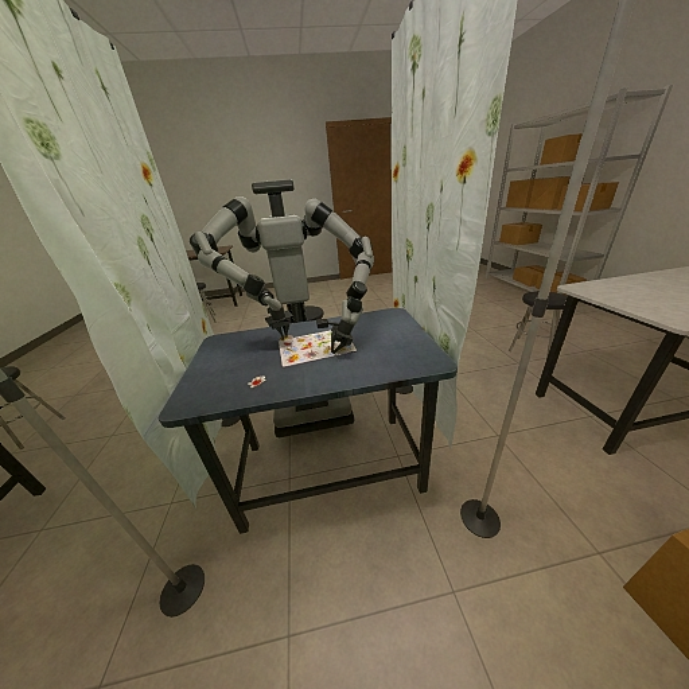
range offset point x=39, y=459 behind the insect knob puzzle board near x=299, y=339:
0.51 m
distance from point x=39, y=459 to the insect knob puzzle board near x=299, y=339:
1.94 m
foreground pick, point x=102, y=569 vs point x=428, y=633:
point x=428, y=633
